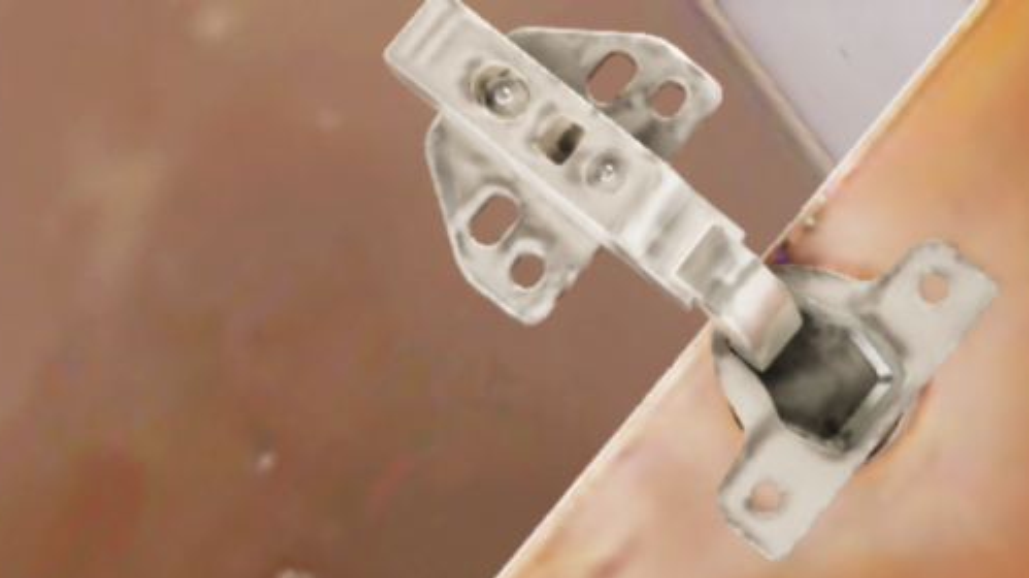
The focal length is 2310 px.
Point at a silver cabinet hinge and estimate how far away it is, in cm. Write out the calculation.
Position in the image: (813, 345)
Edges: (400, 32), (890, 426)
Apparent size = √((890 - 400)² + (426 - 32)²) = 629 px
Actual size ≈ 11.2 cm
Depth = focal length × actual size / apparent size = 2310 × 11.2 / 629 = 41.1 cm
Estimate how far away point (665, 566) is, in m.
0.410
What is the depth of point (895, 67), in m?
1.029
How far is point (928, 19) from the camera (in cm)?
94.2
